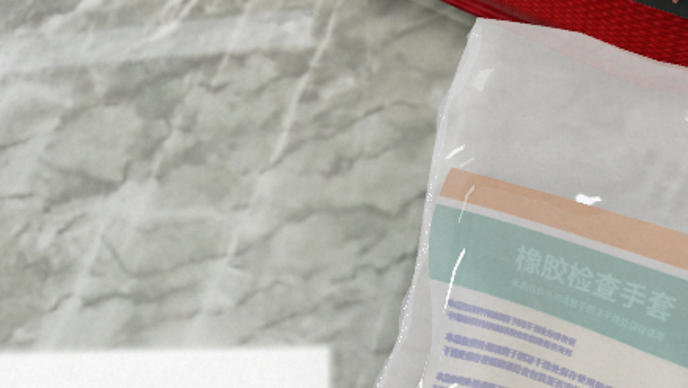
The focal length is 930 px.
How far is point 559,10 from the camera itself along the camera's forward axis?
0.185 m

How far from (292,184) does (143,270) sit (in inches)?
1.44

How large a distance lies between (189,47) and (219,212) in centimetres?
4.0

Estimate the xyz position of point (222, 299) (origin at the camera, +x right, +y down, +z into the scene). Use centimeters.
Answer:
(-2.5, 2.2, 19.1)

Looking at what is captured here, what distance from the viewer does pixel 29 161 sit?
207mm

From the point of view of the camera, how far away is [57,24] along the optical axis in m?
0.218

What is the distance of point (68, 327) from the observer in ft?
0.634

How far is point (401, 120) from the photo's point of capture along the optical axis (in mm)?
198

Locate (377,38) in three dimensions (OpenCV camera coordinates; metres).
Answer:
(0.007, -0.033, 0.205)

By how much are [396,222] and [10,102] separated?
9.5cm

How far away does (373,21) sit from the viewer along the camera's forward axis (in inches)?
8.14

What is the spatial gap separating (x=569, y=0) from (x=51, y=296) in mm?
120

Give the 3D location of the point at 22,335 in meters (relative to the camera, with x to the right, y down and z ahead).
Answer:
(-0.069, 0.030, 0.194)

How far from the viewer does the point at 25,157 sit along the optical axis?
0.208 metres

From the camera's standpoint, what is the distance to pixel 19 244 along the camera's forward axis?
201 mm

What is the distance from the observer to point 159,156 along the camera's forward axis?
8.00 inches

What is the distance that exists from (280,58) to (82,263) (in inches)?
2.45
